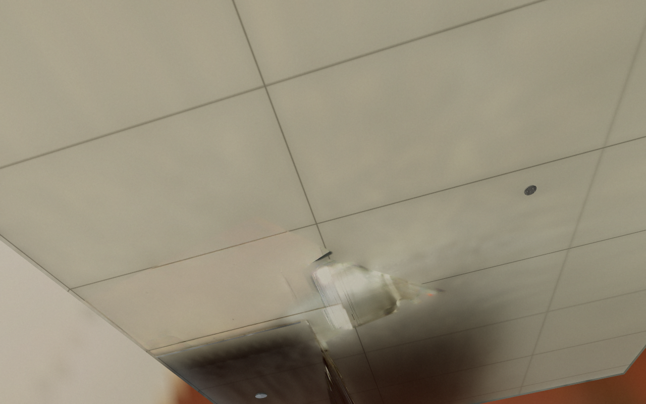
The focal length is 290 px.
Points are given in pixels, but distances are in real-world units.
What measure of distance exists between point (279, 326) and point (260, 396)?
1.496 ft

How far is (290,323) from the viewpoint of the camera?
85.4 centimetres

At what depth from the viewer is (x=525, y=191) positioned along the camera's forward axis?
25.09 inches

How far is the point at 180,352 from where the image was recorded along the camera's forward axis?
2.908 ft

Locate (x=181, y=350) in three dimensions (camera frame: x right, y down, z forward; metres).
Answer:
(-0.423, 0.444, 0.882)

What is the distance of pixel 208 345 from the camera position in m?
0.878

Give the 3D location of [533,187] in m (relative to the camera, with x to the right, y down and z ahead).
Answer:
(0.450, -0.032, 0.632)

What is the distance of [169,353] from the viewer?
886mm

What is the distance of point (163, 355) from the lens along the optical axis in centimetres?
88.9

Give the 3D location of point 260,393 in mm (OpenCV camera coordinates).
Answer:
(-234, 711, 1097)

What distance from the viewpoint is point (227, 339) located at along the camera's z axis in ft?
2.855

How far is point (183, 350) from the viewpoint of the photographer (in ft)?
2.893
